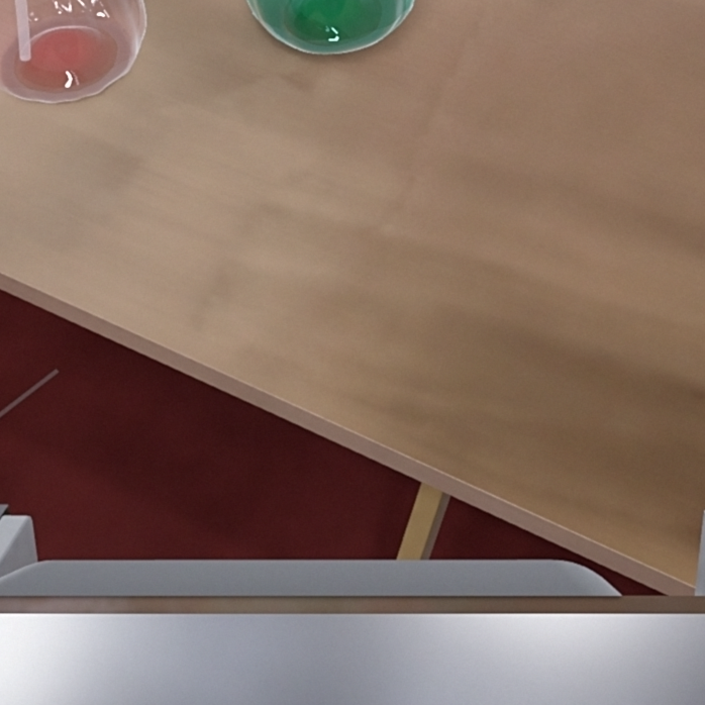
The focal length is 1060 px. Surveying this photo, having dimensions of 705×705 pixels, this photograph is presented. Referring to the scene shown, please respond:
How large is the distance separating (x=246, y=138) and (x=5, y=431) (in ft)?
2.910

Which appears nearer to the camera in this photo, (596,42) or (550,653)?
(550,653)

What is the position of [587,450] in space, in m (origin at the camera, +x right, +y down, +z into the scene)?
(0.090, 0.038, 0.403)

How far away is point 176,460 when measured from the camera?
1255 millimetres

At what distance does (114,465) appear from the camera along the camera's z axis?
125.5 centimetres

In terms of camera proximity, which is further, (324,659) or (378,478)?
(378,478)

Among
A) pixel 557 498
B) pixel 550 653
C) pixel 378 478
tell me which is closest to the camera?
pixel 550 653

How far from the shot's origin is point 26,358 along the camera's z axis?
1.342 meters

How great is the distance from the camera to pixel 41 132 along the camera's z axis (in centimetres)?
50.6

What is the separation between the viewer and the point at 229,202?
1.569 feet

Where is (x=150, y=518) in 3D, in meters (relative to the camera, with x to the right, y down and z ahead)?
(-0.227, 0.187, 1.216)

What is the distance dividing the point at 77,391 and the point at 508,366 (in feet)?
3.193

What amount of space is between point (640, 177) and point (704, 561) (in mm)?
383

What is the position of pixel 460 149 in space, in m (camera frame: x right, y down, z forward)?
(0.050, -0.095, 0.491)

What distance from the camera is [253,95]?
51.5 centimetres

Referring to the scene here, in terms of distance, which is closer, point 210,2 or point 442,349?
point 442,349

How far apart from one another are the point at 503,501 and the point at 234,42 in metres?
0.281

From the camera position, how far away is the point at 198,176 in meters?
0.488

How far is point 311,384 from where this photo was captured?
0.424 metres

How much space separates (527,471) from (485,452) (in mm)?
17

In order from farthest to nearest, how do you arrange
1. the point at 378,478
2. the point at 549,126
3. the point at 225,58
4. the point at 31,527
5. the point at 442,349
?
the point at 378,478, the point at 225,58, the point at 549,126, the point at 442,349, the point at 31,527

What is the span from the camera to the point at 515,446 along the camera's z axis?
405 millimetres

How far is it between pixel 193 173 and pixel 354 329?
116 mm
